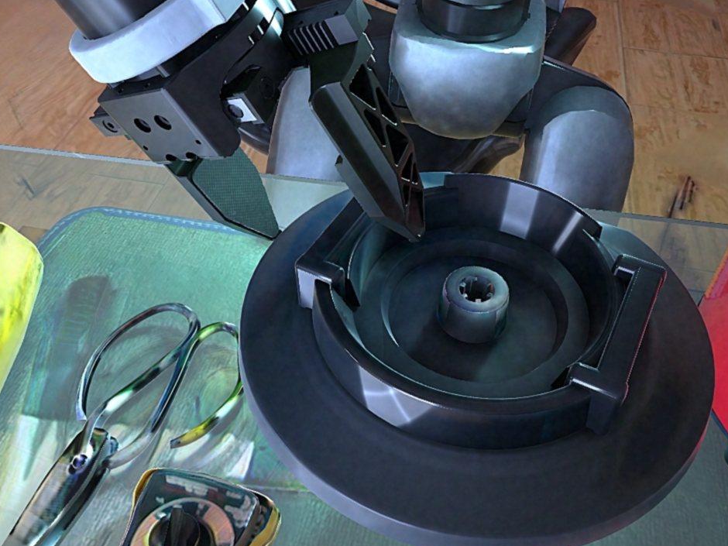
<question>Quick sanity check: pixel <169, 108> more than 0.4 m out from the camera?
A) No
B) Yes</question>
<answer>A)</answer>
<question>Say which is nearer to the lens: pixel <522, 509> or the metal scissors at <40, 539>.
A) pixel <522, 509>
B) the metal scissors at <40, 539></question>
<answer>A)</answer>
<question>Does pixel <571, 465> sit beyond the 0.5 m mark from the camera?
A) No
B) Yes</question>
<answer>A)</answer>
